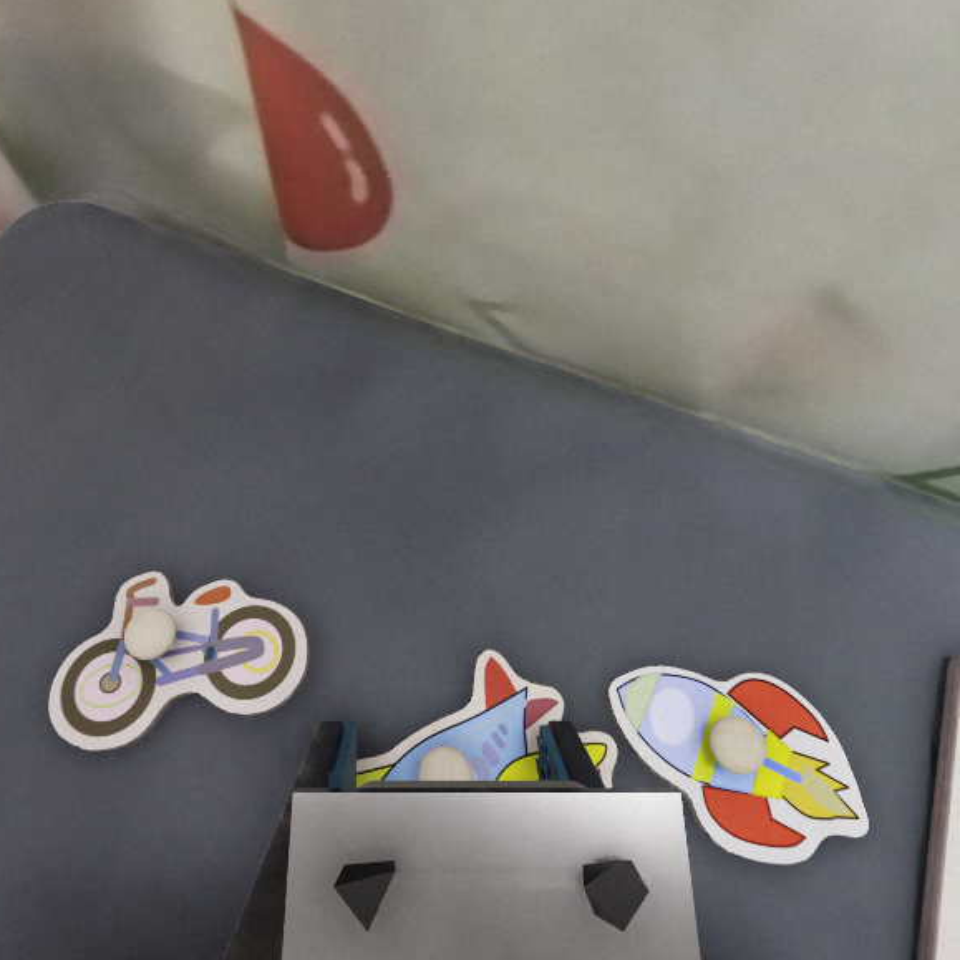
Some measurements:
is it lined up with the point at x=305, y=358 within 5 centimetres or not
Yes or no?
No.
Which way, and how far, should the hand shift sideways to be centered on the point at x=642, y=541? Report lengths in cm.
Right: 6.2 centimetres.
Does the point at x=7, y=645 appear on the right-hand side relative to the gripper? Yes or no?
No.
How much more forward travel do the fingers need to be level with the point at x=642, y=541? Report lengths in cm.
Roughly 4.2 centimetres.
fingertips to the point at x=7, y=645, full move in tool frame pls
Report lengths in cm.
Left: 12.5 centimetres; up: 1.8 centimetres; forward: 2.7 centimetres.
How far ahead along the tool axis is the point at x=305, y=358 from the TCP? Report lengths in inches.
Roughly 3.0 inches.
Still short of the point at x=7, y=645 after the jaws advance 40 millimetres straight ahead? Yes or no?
No.
